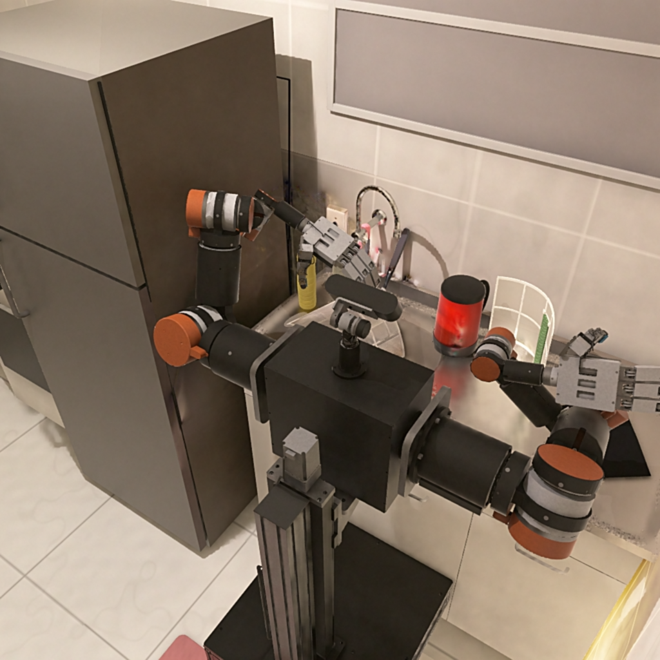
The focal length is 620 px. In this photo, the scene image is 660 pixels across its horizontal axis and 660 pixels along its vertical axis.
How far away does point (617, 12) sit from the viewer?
4.403 ft

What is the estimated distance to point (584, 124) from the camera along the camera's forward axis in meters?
1.493

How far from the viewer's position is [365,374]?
49.74 inches

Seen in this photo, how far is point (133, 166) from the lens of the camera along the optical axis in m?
1.425

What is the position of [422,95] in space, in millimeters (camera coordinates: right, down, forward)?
(251, -639, 1686)

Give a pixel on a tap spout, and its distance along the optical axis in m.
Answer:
(396, 230), 1.743 m

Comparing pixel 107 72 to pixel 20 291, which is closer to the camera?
pixel 107 72

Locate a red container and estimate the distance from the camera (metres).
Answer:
(456,343), 1.790 metres

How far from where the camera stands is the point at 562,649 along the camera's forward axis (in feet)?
5.826

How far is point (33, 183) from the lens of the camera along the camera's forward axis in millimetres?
1580

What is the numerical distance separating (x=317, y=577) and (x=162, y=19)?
1462 millimetres

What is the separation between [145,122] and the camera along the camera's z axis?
55.58 inches

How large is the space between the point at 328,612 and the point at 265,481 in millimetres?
753

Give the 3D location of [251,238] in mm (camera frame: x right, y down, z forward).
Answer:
(-218, -254, 1727)

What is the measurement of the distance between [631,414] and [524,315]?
1.273 ft

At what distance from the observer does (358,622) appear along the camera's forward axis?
70.75 inches

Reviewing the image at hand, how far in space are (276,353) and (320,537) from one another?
402 millimetres

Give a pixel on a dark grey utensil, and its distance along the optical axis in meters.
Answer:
(394, 259), 1.969 meters

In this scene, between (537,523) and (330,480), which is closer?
(537,523)

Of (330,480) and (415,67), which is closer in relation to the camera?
(330,480)
